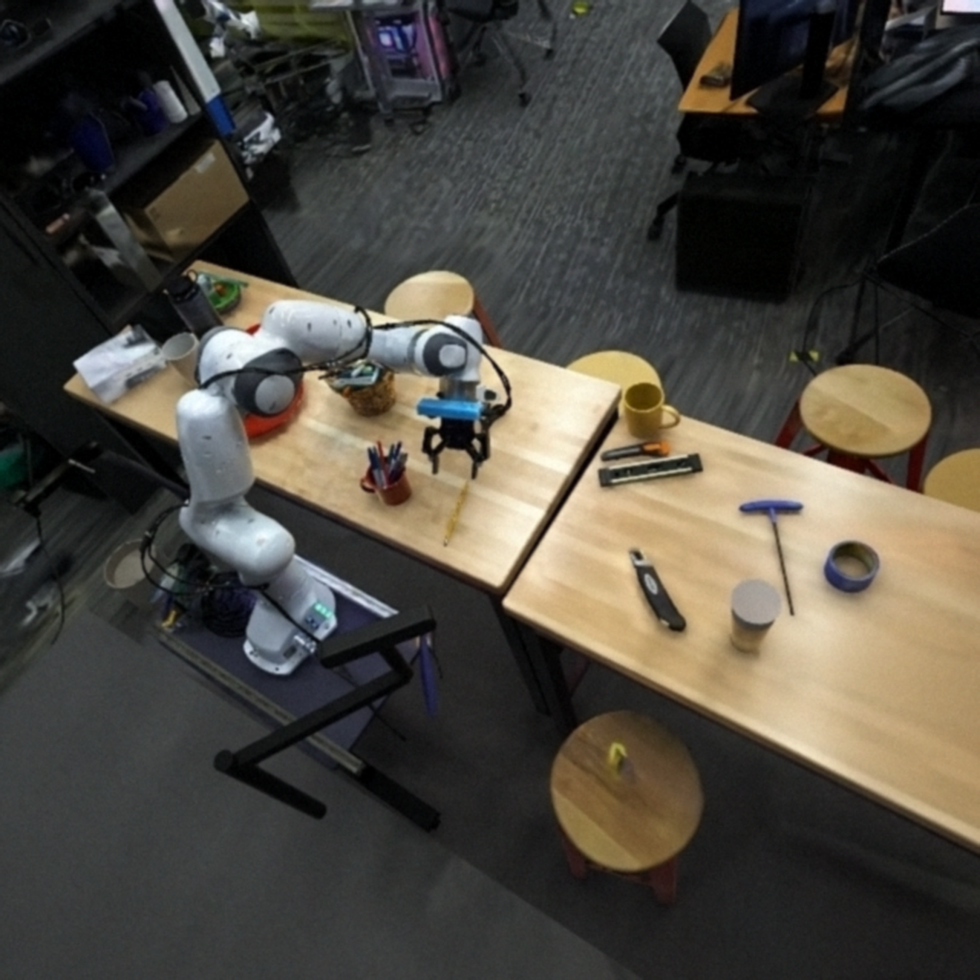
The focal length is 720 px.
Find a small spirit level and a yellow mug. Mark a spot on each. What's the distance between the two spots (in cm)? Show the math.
Small spirit level: pixel (662, 467), depth: about 156.4 cm
Yellow mug: pixel (643, 394), depth: about 162.4 cm
Offset in the image plane: about 16.9 cm
Depth offset = 162.4 - 156.4 = 6.0 cm
Straight-line distance = sqrt(offset in the image plane^2 + depth offset^2) = sqrt(16.9^2 + 6.0^2) = 17.9 cm
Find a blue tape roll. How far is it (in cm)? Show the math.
Position in the image: (867, 553)
Opposite edges: (839, 589), (862, 543)
Apparent size = sqrt((862 - 839)^2 + (589 - 543)^2) = 51 px
Real size: about 9.5 cm
Depth = focal length * real size / apparent size = 720 * 9.5 / 51 = 134.1 cm
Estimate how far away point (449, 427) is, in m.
1.565
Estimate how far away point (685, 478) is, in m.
1.556
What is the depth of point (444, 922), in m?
1.997
